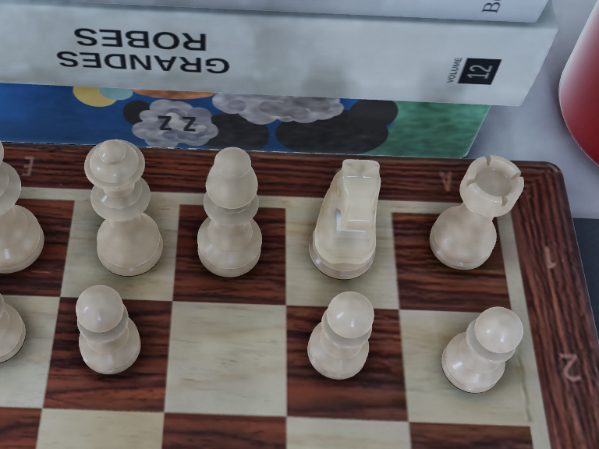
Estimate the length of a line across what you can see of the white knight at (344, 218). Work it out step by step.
Real size ≈ 1.6 cm
Edges: (318, 217), (375, 221)
Size in the image = √((375 − 318)² + (221 − 217)²) = 57 px
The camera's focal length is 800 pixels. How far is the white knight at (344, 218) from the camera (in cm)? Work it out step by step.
Distance from the camera = focal length × real size ÷ size in the image = 800 × 1.6 ÷ 57 = 22.5 cm
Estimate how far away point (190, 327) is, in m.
0.209
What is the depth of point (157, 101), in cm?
25.1
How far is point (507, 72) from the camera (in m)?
0.230
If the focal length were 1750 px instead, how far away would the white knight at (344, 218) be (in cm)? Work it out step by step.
Distance from the camera = focal length × real size ÷ size in the image = 1750 × 1.6 ÷ 57 = 49.1 cm
